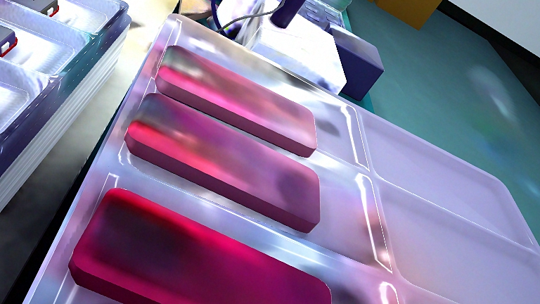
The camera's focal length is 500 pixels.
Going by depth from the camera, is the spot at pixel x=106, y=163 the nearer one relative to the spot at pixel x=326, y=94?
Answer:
yep
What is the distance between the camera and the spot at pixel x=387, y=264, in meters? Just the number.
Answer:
0.296
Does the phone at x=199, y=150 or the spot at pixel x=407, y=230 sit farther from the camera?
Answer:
spot at pixel x=407, y=230
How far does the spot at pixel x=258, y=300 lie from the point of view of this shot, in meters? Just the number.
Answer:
0.216
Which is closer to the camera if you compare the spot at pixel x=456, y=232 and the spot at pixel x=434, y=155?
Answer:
spot at pixel x=456, y=232
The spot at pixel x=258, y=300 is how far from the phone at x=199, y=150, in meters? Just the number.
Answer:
0.091
